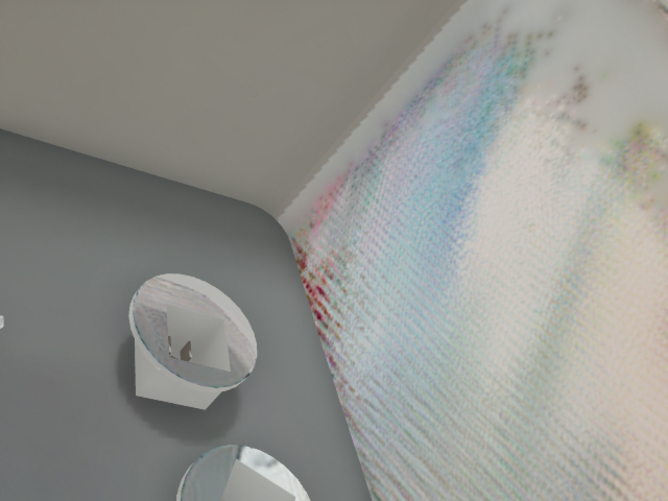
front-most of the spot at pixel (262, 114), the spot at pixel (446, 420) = The spot at pixel (446, 420).
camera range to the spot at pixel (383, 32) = 26.3 cm.
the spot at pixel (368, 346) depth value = 24.5 cm.
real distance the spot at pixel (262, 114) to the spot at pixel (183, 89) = 3.0 cm.
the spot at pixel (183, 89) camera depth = 24.9 cm.
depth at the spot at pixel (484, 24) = 25.6 cm.
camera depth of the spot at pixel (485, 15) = 25.7 cm.
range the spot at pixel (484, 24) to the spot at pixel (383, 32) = 3.3 cm.
